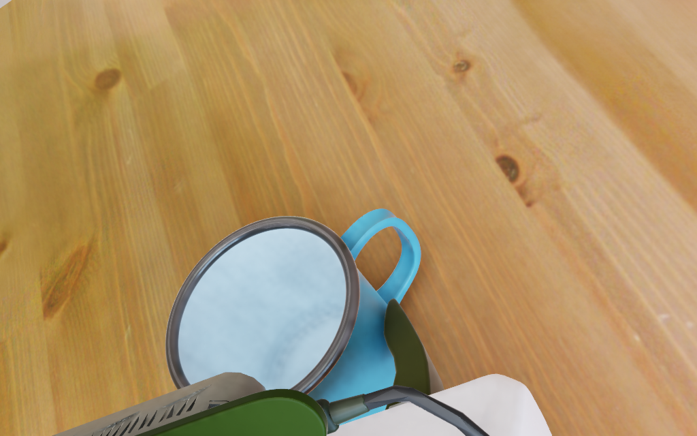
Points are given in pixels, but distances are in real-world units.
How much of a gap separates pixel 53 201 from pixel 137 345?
15.5 cm

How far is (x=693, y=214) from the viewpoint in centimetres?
36.4

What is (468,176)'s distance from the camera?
427 millimetres

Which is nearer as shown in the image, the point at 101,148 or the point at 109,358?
the point at 109,358

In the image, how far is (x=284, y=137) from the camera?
0.502 meters

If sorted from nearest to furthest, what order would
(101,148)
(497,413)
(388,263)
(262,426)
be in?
(262,426) → (497,413) → (388,263) → (101,148)

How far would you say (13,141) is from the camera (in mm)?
631

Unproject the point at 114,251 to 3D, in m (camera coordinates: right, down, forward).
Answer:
(-0.145, 0.021, 0.517)

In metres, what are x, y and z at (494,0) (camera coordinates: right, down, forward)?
(0.085, -0.126, 0.484)

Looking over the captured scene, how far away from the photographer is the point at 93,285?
0.510 metres

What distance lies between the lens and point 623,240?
0.372 meters

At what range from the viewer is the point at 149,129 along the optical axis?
56.5 cm

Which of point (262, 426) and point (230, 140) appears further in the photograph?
point (230, 140)

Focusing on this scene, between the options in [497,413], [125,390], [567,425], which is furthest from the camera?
[125,390]

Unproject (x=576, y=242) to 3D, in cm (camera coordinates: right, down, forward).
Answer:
(10.4, 1.1, 38.2)

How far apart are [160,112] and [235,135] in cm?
7.6

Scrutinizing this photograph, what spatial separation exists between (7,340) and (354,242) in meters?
0.278

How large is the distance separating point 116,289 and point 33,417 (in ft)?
0.279

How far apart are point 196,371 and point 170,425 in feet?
0.510

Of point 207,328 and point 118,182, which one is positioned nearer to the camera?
point 207,328

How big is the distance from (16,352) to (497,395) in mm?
363

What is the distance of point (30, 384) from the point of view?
19.28 inches

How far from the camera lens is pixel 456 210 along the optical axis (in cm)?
42.0
